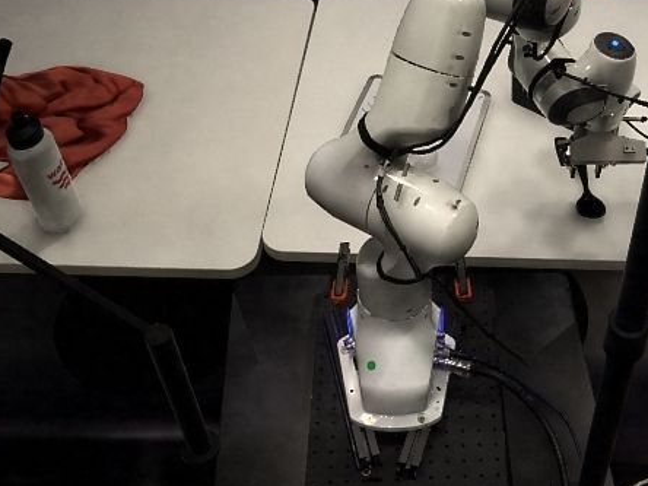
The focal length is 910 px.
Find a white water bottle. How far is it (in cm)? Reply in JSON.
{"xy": [45, 175], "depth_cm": 166.7}
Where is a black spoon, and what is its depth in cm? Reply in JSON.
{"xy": [597, 207], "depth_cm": 180.2}
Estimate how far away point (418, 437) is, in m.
1.370
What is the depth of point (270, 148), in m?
1.936
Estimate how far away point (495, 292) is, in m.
1.609
